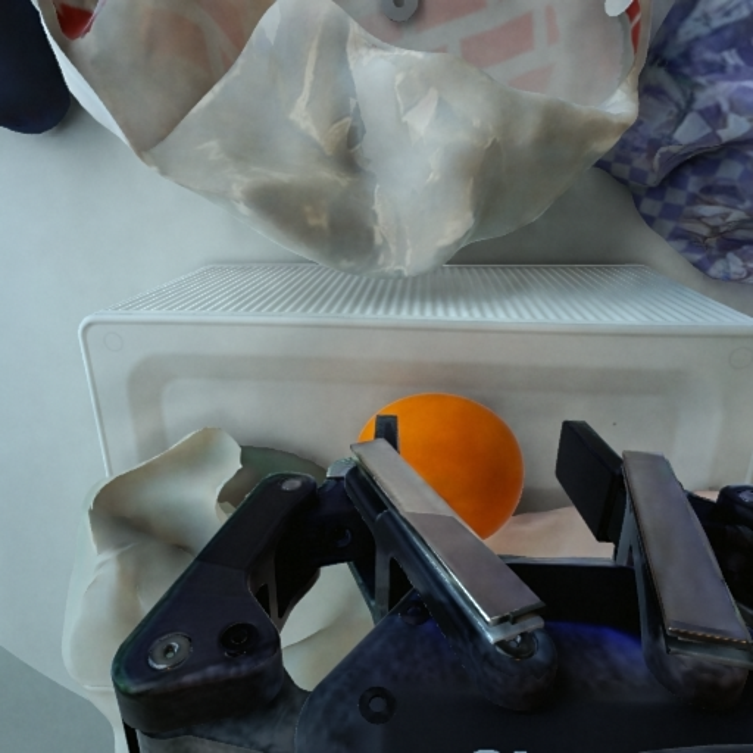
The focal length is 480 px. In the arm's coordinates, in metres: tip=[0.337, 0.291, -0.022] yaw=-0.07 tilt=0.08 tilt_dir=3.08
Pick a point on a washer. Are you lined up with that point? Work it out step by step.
Washer: pixel (408, 12)
Going straight down, the gripper lands at: (462, 371)
Offset right in the picture ~ -0.040 m
Offset up in the picture ~ 0.206 m
Picture right, in the arm's axes = (cos(yaw), sin(yaw)) = (cos(-0.07), sin(-0.07)) = (0.998, -0.070)
Picture up, in the arm's axes = (-sin(yaw), cos(yaw)) = (0.070, 0.998)
Move = offset right * picture right + offset up * picture up = -0.040 * (0.998, -0.070) + 0.206 * (0.070, 0.998) = (-0.026, 0.208) m
Target = tip + move = (0.337, 0.291) + (-0.026, 0.208) = (0.311, 0.499) m
Length of the move = sqrt((-0.026)**2 + 0.208**2) = 0.210 m
Lined up (within 0.02 m)? 0.210 >= 0.02, so no
